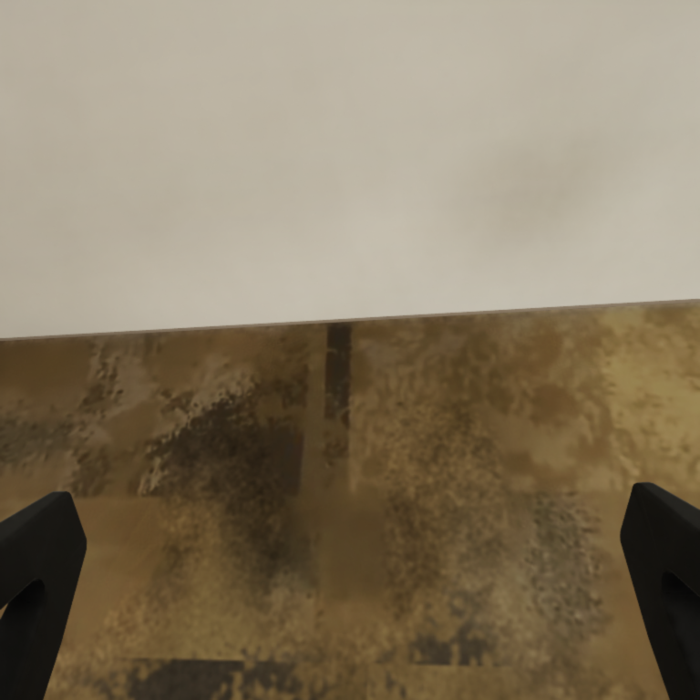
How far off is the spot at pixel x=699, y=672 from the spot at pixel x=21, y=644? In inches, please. Close to 4.1 in.
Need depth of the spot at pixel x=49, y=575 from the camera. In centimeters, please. 10.0 cm from the camera.
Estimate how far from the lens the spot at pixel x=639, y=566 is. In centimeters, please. Maybe 10.4 cm.
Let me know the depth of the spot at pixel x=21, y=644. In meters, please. Close to 0.094 m.
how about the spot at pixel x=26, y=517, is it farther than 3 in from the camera yes
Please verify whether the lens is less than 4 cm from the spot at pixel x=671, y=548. no
